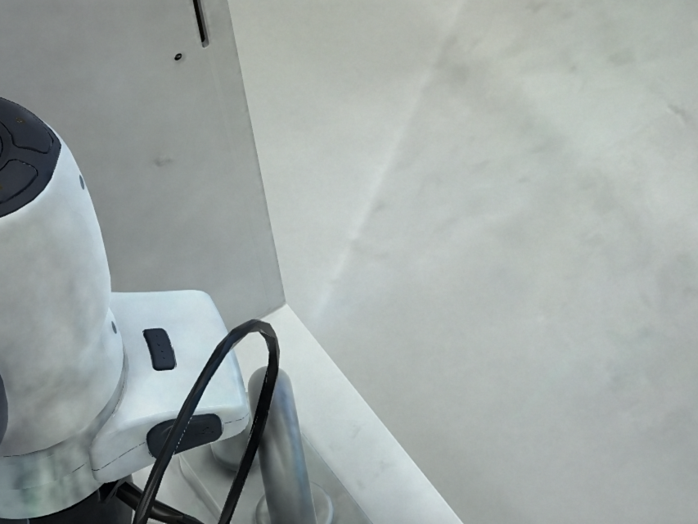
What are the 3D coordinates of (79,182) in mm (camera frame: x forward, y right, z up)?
(806, -95, 28)

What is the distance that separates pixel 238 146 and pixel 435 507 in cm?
20.1

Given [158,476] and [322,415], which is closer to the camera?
[158,476]

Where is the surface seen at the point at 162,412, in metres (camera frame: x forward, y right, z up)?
(0.890, -0.073, -0.059)

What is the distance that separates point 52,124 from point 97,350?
0.184m

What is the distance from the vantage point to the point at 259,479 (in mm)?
1119

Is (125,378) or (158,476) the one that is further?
(125,378)

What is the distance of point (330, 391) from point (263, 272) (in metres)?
0.071

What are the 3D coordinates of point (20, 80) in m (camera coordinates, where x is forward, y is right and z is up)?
(0.981, -0.142, 0.078)

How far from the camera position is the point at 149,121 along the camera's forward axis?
1046 millimetres

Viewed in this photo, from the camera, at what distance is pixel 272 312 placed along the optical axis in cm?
119.9

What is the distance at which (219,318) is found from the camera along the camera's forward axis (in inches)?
36.63

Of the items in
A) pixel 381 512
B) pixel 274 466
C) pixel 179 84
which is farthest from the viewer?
pixel 381 512

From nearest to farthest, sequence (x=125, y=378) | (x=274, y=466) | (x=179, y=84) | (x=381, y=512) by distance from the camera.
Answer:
1. (x=125, y=378)
2. (x=274, y=466)
3. (x=179, y=84)
4. (x=381, y=512)

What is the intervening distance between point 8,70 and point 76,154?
7.2 cm

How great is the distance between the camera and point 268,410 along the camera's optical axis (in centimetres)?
94.6

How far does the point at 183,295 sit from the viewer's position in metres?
0.932

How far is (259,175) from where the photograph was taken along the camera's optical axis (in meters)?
1.119

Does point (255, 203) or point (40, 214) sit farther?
point (255, 203)

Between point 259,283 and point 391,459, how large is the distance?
118 millimetres

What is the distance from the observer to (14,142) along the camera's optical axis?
79.0 centimetres

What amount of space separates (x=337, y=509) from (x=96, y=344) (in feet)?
0.926

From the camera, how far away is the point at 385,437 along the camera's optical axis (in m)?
1.145
